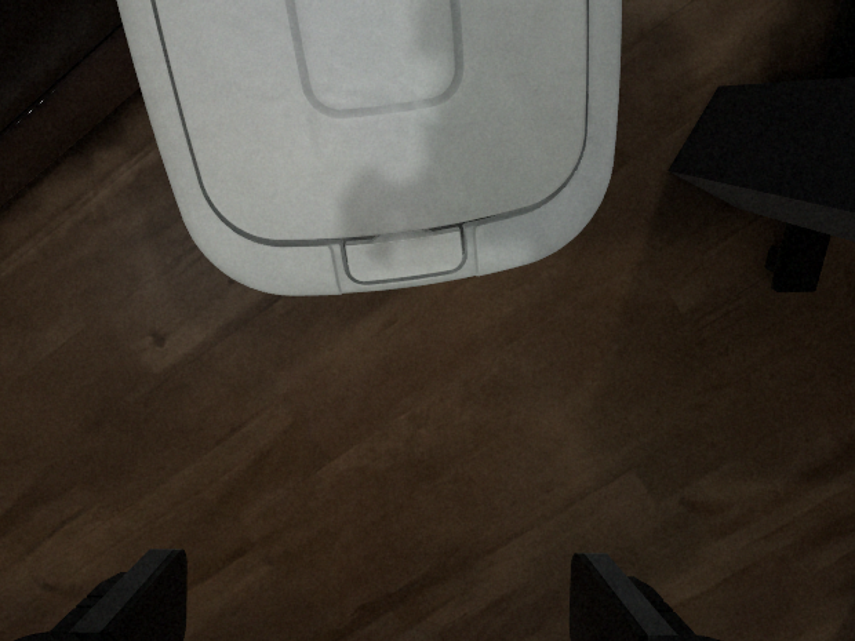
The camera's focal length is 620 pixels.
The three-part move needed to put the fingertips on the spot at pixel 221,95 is 0.106 m left, 0.197 m up and 0.265 m forward.
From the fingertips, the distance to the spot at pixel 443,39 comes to 0.346 m.
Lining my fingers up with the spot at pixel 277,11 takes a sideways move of 0.066 m left.
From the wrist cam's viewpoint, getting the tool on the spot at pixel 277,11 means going up.
